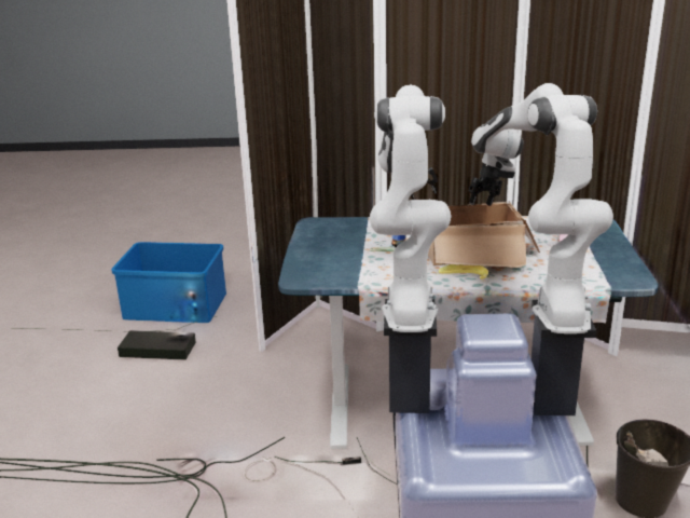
Can you tell me which is farther away, the blue crate at (176, 283) or the waste bin at (643, 490)?

the blue crate

In this image, is the yellow banana at (483, 272) over 4 m away from the camera? Yes or no?

no

What's the distance to the black rectangular slab at (164, 342) from the camera position?

about 3.83 m

